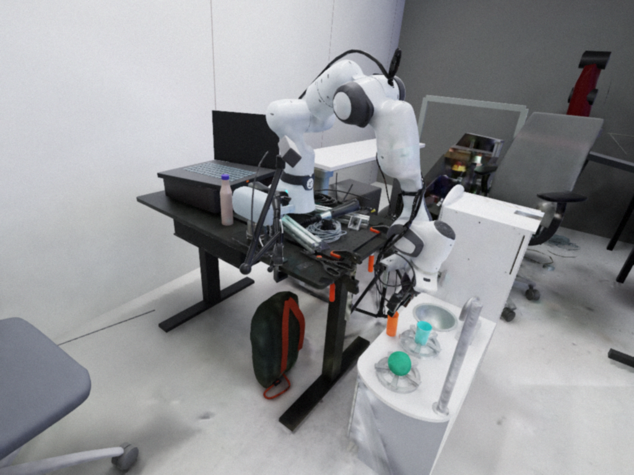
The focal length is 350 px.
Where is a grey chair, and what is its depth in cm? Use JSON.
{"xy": [542, 183], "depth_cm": 206.5}
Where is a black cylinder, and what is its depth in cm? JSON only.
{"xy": [339, 209], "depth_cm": 130.8}
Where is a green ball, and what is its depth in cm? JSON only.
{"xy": [395, 364], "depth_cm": 99.0}
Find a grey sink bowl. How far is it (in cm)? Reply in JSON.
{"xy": [441, 318], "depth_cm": 135.4}
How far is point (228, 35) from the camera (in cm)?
195.8
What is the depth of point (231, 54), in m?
2.012
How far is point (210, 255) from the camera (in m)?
1.805
